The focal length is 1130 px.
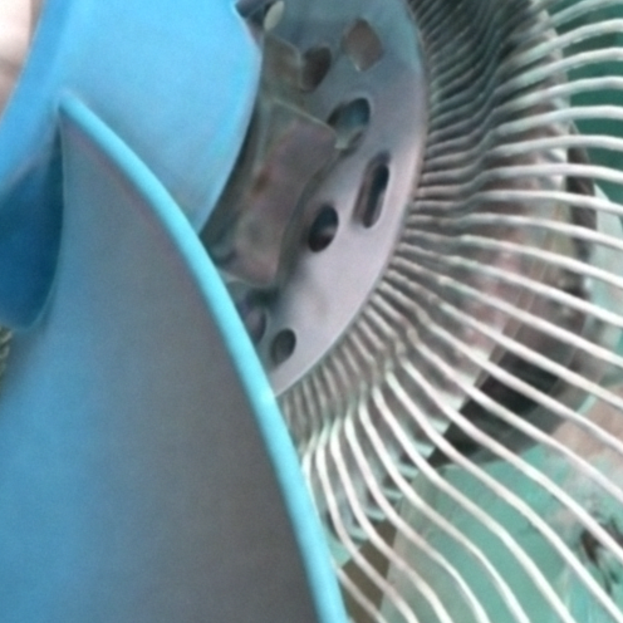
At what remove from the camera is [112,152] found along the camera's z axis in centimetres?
14.1

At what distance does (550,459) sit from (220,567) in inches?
28.36

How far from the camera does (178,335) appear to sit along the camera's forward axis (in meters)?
0.118

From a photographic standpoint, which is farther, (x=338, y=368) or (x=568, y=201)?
(x=338, y=368)

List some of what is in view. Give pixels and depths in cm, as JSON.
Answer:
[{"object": "white back wire guard", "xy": [410, 53], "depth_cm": 19.9}]

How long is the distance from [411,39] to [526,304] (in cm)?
4.9

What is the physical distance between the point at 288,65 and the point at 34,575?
0.107 m

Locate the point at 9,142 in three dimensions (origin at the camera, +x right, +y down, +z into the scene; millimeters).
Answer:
(-42, -23, 158)

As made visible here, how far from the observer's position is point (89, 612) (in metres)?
0.139

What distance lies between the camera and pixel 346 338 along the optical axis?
0.648 feet

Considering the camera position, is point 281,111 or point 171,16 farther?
point 281,111

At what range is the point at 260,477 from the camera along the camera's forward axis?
97 millimetres

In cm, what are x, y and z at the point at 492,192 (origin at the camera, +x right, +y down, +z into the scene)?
(2.6, -1.7, 17.0)

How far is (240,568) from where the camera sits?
3.97 inches

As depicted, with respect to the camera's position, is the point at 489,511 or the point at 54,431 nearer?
the point at 54,431

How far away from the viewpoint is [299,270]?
0.204 meters

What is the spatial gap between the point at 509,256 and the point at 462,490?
0.672 meters

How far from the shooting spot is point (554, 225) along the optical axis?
0.523 ft
